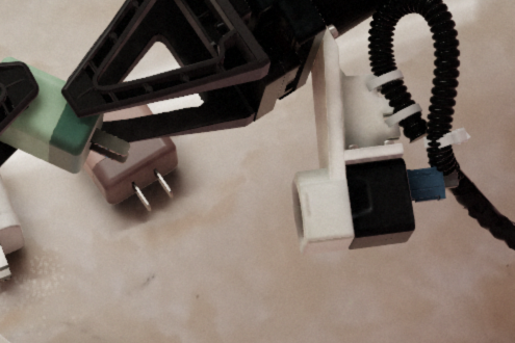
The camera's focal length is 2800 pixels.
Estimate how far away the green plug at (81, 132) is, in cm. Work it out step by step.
Real size ≈ 4.6 cm
Opposite edges: (27, 108), (128, 154)
Size in the image = √((128 - 27)² + (154 - 108)²) = 111 px
Distance from the camera = focal length · real size / size in the image = 2800 · 4.6 / 111 = 116.0 cm
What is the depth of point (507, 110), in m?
1.385
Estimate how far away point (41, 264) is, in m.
1.371
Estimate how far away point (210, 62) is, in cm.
111.6
